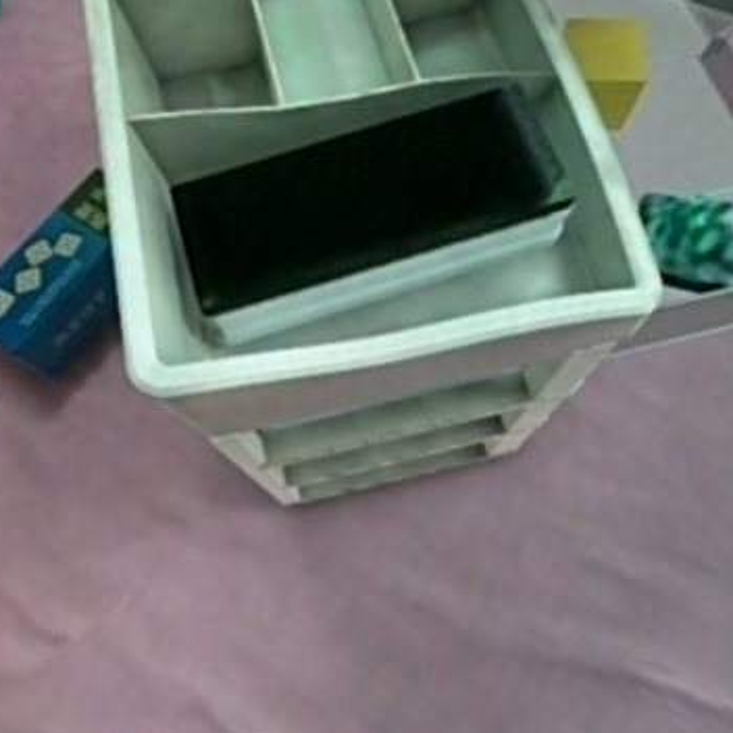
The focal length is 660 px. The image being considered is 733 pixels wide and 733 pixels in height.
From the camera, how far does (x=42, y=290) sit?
0.391 meters

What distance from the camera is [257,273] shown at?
7.79 inches

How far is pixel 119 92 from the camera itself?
194 mm

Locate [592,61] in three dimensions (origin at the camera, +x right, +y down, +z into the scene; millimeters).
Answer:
(96, -134, 291)

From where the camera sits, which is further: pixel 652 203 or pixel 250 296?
pixel 652 203

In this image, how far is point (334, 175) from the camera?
8.19 inches

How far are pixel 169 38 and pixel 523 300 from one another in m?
0.163

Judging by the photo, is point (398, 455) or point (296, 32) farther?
point (398, 455)

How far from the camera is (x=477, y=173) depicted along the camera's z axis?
0.207m

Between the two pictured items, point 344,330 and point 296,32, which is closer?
point 344,330

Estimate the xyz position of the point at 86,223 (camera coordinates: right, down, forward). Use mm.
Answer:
(-181, -93, 404)

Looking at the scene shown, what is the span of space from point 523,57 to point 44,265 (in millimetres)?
305

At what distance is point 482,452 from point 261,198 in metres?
0.240

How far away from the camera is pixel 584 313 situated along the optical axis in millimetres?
192

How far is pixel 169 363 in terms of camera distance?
0.584ft

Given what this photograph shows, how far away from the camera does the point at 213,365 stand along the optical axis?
0.558 ft

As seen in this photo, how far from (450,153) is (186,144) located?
0.285 ft
